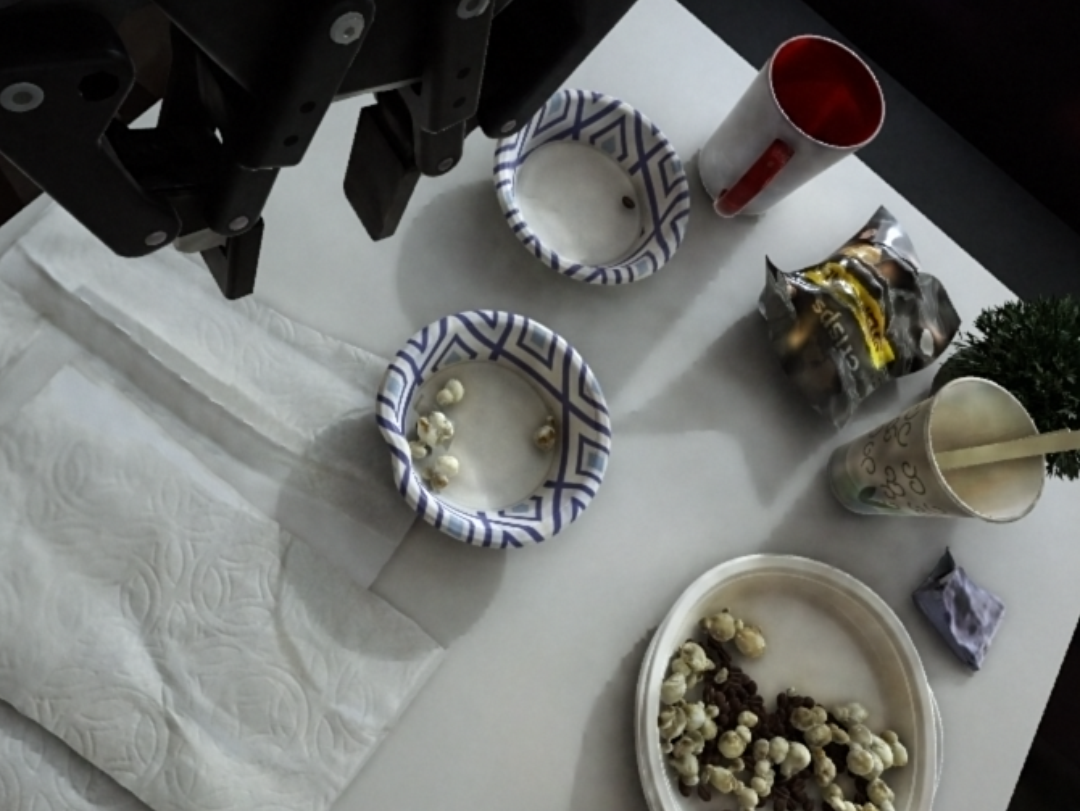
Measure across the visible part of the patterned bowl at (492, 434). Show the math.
Real size ≈ 15.1 cm
Edge pixels: (460, 312), (531, 544)
Apparent size = √((531 - 460)² + (544 - 312)²) = 243 px
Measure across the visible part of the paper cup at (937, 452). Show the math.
Real size ≈ 8.4 cm
Edge pixels: (933, 515), (942, 387)
Apparent size = √((942 - 933)² + (515 - 387)²) = 128 px
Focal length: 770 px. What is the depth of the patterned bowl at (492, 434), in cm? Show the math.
Depth = focal length · real size / apparent size = 770 · 15.1 / 243 = 47.8 cm
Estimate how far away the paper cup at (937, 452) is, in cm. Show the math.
Depth = focal length · real size / apparent size = 770 · 8.4 / 128 = 50.5 cm
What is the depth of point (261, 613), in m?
0.447
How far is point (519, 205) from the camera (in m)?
0.563
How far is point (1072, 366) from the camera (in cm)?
52.2
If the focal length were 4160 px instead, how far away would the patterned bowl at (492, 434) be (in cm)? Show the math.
Depth = focal length · real size / apparent size = 4160 · 15.1 / 243 = 258.5 cm
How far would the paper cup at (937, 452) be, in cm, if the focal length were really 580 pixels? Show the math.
Depth = focal length · real size / apparent size = 580 · 8.4 / 128 = 38.1 cm
